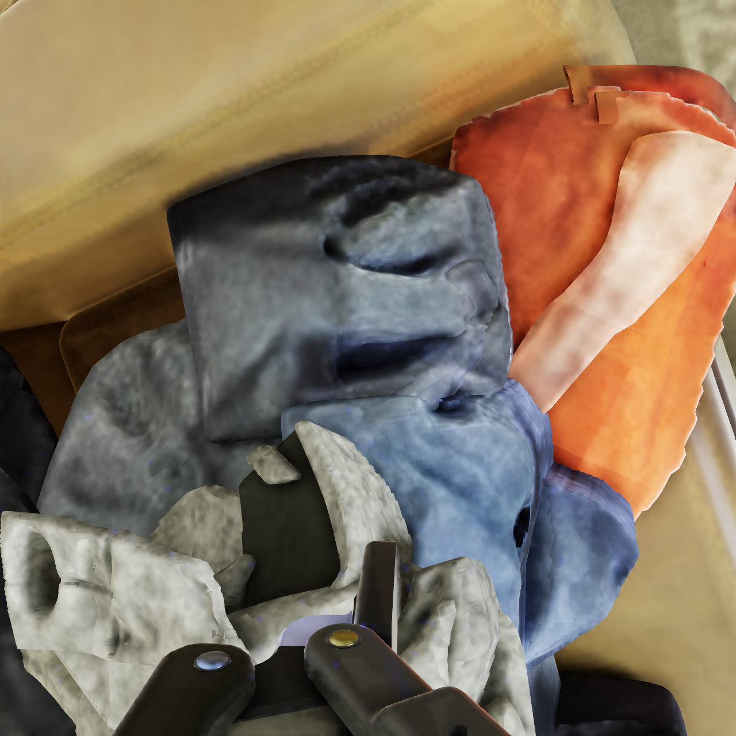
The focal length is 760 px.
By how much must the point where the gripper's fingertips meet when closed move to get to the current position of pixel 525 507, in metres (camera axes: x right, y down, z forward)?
(0.044, 0.032, 0.247)

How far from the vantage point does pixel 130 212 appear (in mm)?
470

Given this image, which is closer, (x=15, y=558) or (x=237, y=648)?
(x=237, y=648)

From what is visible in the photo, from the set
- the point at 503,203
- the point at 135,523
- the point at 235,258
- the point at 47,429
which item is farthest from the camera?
the point at 47,429

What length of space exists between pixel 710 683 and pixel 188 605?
450mm

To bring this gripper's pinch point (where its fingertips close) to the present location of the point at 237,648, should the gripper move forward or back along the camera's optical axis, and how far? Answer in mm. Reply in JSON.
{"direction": "back", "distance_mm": 53}

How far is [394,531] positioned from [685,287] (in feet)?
0.92

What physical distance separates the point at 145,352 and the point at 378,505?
0.793ft

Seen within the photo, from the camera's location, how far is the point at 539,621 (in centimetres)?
43.0

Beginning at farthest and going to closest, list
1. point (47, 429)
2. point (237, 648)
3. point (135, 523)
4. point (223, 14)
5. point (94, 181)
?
point (47, 429), point (135, 523), point (94, 181), point (223, 14), point (237, 648)

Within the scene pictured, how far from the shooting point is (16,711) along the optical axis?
1.278 feet

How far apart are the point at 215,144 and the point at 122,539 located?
222 millimetres

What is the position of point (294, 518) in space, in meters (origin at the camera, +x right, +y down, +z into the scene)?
(-0.031, 0.062, 0.314)

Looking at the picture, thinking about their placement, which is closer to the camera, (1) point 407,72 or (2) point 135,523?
(1) point 407,72

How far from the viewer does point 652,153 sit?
0.45 metres

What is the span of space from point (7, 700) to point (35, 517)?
0.17 meters

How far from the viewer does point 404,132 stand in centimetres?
51.5

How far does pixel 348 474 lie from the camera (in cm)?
31.8

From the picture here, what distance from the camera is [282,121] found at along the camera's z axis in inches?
15.77

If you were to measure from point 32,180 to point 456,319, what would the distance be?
0.784 ft

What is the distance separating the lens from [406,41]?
13.73 inches

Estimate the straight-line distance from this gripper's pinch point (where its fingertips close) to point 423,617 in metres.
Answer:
0.14

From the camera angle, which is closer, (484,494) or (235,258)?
(484,494)

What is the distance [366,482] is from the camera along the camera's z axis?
33.2cm

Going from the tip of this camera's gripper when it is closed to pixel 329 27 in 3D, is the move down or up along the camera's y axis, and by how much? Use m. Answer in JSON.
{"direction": "up", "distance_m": 0.191}

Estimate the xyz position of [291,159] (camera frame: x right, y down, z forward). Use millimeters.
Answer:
(-49, -133, 482)

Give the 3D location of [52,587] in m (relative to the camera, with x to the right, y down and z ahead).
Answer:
(-0.128, 0.089, 0.307)
